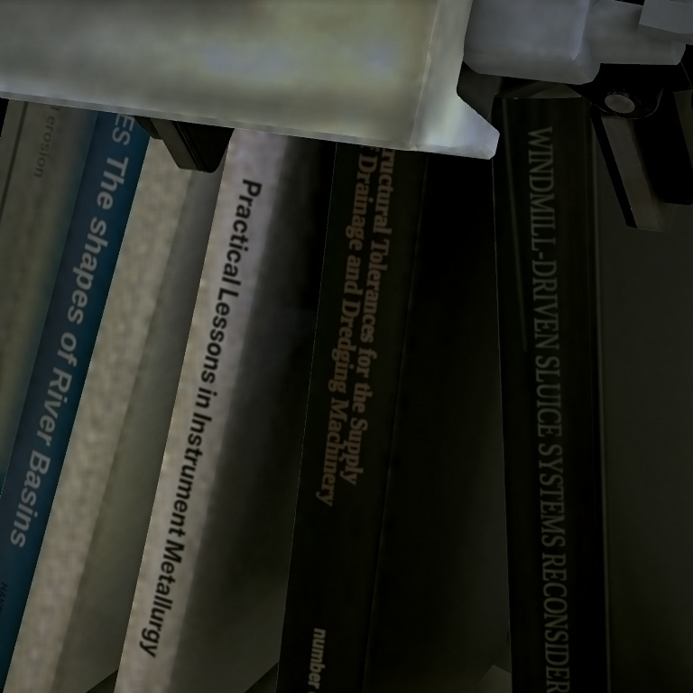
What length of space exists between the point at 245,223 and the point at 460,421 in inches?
4.12

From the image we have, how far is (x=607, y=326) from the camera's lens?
56.7 cm

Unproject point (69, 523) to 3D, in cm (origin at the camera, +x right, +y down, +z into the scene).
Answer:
(-7.0, 4.5, 60.1)

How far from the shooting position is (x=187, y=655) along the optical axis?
1.992 feet

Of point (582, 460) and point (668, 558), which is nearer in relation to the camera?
point (582, 460)

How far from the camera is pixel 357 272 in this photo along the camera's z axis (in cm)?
57.0

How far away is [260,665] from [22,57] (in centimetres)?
42.9

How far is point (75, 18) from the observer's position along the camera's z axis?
26.4 centimetres

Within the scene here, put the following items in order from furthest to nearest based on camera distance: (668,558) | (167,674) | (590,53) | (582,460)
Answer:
(668,558) > (167,674) > (582,460) > (590,53)

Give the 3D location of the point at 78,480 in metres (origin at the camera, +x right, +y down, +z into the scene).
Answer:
(-0.068, 0.034, 0.598)

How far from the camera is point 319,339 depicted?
22.67 inches

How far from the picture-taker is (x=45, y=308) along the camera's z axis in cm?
60.8

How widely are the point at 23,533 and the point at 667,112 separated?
0.273 metres

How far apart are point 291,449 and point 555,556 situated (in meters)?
0.102

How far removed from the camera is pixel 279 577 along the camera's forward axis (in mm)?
668

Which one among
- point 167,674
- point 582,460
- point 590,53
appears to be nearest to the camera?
point 590,53

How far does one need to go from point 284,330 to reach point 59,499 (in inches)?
2.82

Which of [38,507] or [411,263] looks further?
[38,507]

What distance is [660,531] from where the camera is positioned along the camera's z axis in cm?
63.3

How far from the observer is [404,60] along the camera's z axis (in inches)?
9.77

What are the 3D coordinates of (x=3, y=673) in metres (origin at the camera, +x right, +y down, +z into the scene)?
(-0.091, 0.086, 0.625)

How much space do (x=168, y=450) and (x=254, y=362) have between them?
0.100 ft

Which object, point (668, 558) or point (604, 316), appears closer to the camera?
point (604, 316)
